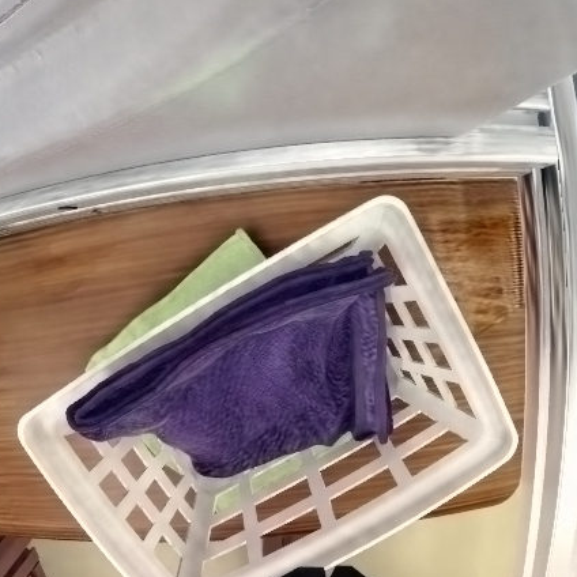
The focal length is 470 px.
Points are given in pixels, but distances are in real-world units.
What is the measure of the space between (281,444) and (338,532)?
5.0 centimetres

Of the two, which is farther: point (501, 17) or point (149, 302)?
point (149, 302)

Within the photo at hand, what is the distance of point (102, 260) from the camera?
0.678 feet

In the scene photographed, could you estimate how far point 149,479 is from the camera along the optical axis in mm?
175

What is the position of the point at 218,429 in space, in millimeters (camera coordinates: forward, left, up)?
(179, 29, -56)

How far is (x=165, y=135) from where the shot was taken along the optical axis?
13.0 cm

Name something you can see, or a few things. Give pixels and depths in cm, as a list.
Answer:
- white basket (351, 531): 14.7 cm
- purple towel (279, 349): 17.3 cm

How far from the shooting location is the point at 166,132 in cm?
12.7

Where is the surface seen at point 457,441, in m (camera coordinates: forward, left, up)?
(0.215, -0.085, -0.077)

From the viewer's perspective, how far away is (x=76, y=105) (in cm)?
10.5

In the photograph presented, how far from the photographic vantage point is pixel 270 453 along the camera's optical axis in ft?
0.618

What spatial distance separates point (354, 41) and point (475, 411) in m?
0.126

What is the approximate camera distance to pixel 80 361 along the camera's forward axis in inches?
8.29

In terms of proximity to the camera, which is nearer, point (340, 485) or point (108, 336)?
point (340, 485)

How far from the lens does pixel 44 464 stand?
0.137 metres

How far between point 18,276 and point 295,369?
5.77 inches

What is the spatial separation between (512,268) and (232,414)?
14.7cm

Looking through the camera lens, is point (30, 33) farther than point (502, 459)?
No
